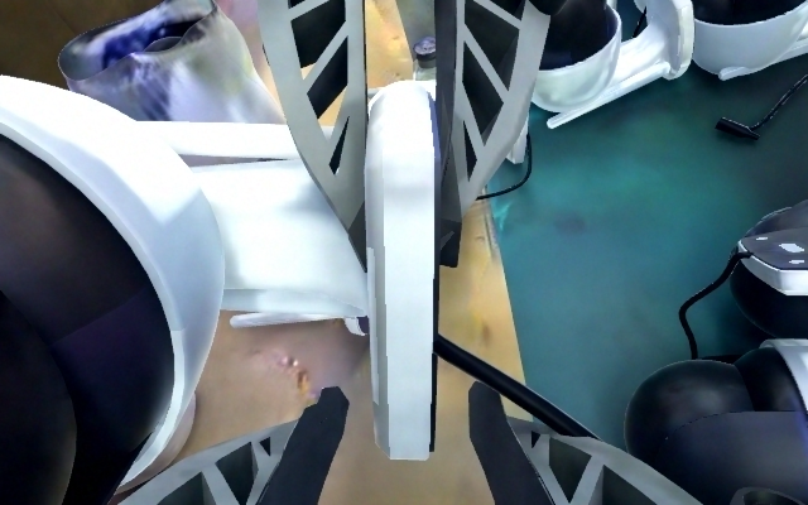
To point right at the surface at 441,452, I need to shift 3.4 cm to the right and 14.1 cm down.
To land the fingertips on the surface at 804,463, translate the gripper 18.8 cm to the right, 7.4 cm down and 9.0 cm forward.
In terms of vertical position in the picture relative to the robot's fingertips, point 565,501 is further down.
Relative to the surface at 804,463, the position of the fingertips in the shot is higher.
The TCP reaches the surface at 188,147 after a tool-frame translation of 6.3 cm to the left, 6.5 cm up and 4.1 cm forward.
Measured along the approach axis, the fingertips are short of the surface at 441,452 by 21.9 cm.
